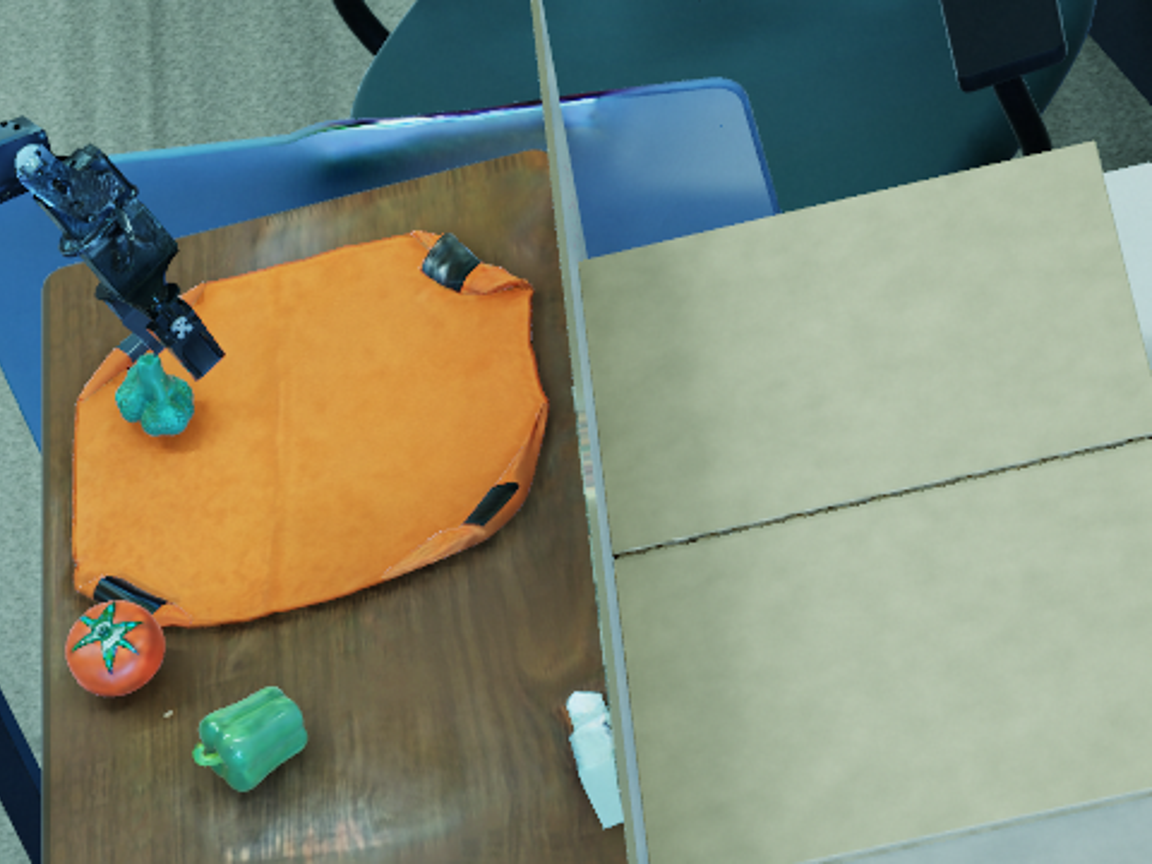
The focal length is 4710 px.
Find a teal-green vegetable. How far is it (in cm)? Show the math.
Location: (169, 409)
Opposite edges: (135, 422), (176, 376)
Span in pixels = √((176 − 135)² + (422 − 376)²) = 62 px
True span ≈ 3.9 cm
Depth = focal length × true span ÷ span in pixels = 4710 × 3.9 ÷ 62 = 296.3 cm
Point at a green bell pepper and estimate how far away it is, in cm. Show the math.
Location: (243, 742)
Opposite edges: (211, 766), (292, 702)
Span in pixels = √((292 − 211)² + (766 − 702)²) = 103 px
True span ≈ 5.9 cm
Depth = focal length × true span ÷ span in pixels = 4710 × 5.9 ÷ 103 = 269.8 cm
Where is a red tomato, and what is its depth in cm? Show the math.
Location: (135, 639)
Opposite edges: (79, 683), (148, 614)
Span in pixels = √((148 − 79)² + (683 − 614)²) = 98 px
True span ≈ 5.8 cm
Depth = focal length × true span ÷ span in pixels = 4710 × 5.8 ÷ 98 = 278.8 cm
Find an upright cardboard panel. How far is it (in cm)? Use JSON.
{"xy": [570, 260], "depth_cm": 274.9}
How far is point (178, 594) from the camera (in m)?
2.856
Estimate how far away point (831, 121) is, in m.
3.312
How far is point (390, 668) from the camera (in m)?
2.771
